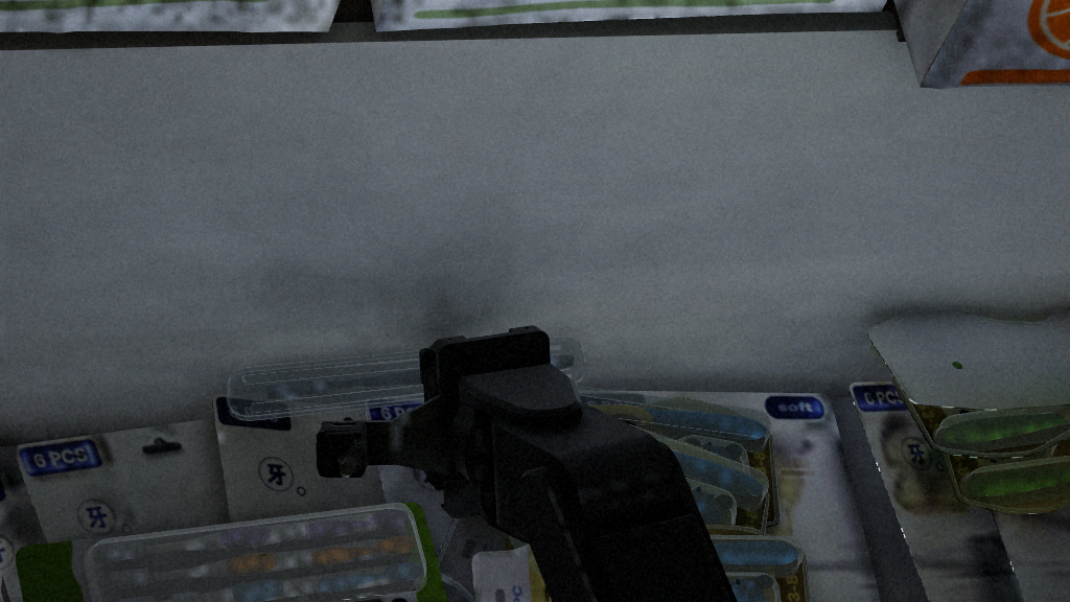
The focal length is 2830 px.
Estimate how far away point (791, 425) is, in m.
1.781
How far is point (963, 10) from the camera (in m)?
1.358
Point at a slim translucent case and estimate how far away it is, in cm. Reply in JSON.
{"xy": [382, 383], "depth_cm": 165.1}
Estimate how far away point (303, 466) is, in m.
1.658
